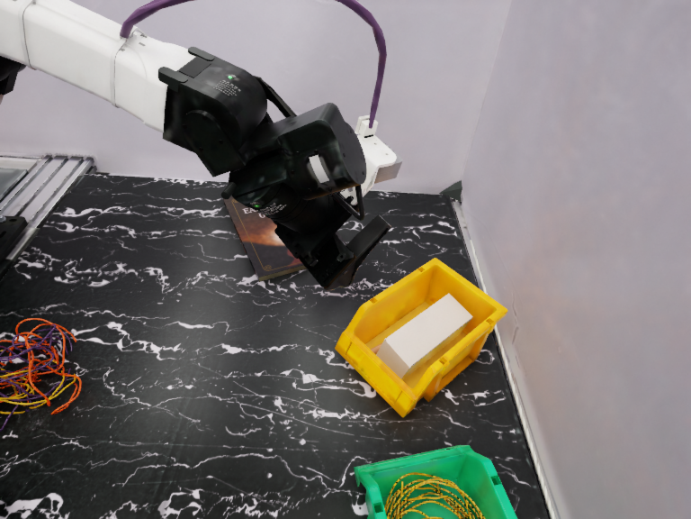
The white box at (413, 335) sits 53.5 centimeters from the camera.
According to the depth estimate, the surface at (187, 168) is 88.3 centimeters from the camera.
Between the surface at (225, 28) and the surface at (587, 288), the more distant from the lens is the surface at (225, 28).
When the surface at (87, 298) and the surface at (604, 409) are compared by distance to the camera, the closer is the surface at (604, 409).
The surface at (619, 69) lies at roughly 40.3 centimeters from the camera.
